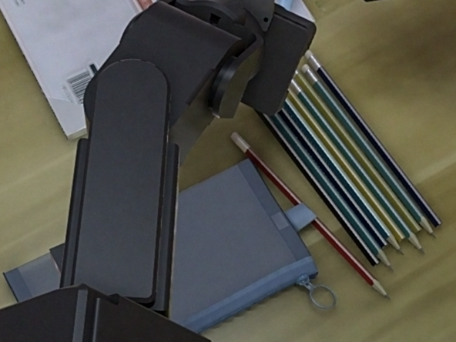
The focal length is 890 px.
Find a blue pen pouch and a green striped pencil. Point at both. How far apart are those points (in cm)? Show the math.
Blue pen pouch: at (219, 271), depth ≈ 69.5 cm
Green striped pencil: at (412, 210), depth ≈ 71.4 cm
Offset in the image plane ≈ 16.4 cm
Depth offset = 71.4 - 69.5 = 1.9 cm
Total distance = √(offset in the image plane² + depth offset²) = √(16.4² + 1.9²) = 16.5 cm
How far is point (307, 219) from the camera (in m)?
0.703
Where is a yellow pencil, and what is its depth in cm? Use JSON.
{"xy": [334, 152], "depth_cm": 73.1}
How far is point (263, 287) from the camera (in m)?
0.687
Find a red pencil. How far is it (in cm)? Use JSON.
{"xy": [373, 280], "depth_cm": 69.3}
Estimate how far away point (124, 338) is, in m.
0.413
